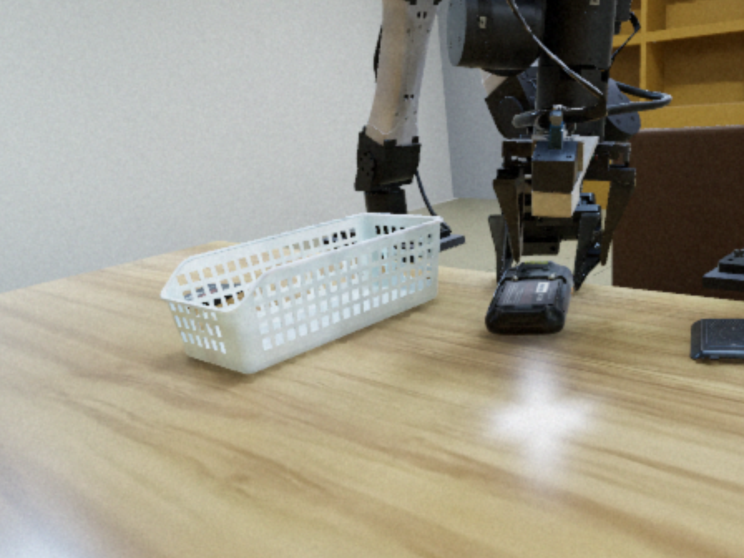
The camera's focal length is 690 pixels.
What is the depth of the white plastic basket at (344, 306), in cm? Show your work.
Actual span: about 25.9 cm
Edge pixels: (176, 326), (438, 258)
Apparent span = sqrt((438 - 176)^2 + (326 - 258)^2) = 271 px
Depth = focal length * actual span / apparent span = 690 * 25.9 / 271 = 65.9 cm
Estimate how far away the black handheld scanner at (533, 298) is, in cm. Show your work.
Actual span: about 7.2 cm
Edge pixels: (493, 298), (571, 298)
Apparent span = 571 - 493 = 78 px
Depth = focal length * actual span / apparent span = 690 * 7.2 / 78 = 63.7 cm
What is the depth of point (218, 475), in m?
0.416
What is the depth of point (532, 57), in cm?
52.0
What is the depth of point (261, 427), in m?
0.473
